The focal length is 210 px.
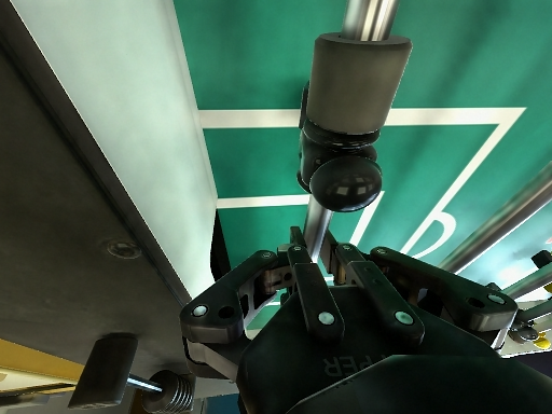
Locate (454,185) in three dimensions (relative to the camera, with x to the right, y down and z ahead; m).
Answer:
(0.200, -0.024, 0.238)

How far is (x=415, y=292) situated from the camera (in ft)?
0.348

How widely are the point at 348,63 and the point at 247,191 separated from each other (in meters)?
0.159

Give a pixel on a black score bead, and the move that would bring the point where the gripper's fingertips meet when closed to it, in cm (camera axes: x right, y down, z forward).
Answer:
[167, 378], offset (-12.7, 13.7, 2.7)

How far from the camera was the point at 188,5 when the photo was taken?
0.382 ft

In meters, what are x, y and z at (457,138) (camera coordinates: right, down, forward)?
(0.166, -0.063, 0.195)

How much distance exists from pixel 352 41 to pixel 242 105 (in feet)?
0.343

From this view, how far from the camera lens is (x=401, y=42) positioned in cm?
6.4

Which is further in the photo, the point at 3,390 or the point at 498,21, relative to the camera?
the point at 3,390

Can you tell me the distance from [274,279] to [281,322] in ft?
0.137

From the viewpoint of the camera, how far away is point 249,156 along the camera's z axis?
0.186 metres

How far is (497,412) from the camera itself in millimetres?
29

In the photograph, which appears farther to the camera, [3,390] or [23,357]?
[3,390]

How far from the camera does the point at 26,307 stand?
104 mm

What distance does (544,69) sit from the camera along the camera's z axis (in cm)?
16.0

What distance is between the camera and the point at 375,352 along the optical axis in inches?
2.59

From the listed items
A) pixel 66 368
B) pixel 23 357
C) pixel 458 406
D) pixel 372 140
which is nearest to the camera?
pixel 458 406

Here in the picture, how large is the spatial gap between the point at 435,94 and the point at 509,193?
19.8 centimetres
